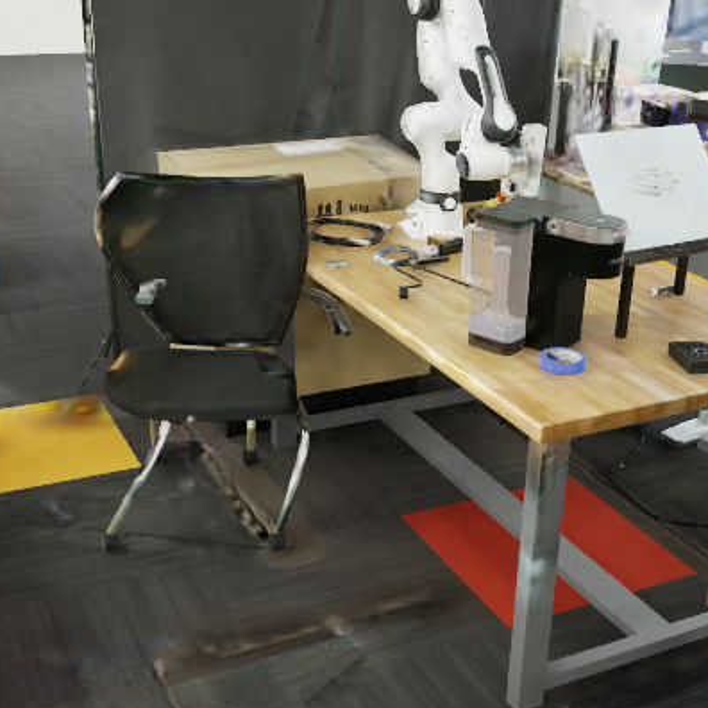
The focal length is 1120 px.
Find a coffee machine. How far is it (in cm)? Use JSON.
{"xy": [553, 278], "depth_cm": 245.8}
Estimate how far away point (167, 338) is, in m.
3.14
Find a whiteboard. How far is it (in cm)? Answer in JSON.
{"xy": [640, 186], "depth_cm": 264.5}
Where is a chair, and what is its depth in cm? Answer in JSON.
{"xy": [210, 258], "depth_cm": 315.0}
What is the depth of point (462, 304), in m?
2.82
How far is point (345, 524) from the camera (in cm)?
327.3
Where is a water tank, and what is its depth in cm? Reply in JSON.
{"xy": [508, 308], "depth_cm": 246.5}
